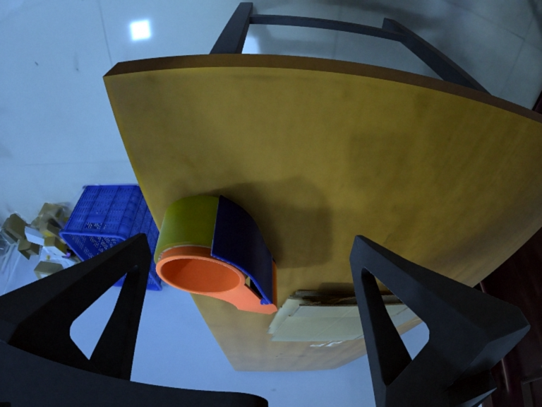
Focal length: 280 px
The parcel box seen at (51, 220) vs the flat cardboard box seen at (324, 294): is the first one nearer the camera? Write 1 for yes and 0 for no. 0
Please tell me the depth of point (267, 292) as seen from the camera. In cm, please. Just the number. 26.4
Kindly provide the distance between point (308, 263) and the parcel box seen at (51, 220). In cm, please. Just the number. 173.7
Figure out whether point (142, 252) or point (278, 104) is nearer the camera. point (142, 252)
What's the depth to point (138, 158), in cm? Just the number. 20.3
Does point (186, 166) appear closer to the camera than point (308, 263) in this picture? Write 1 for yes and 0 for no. 1
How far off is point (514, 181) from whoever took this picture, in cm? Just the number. 22.1
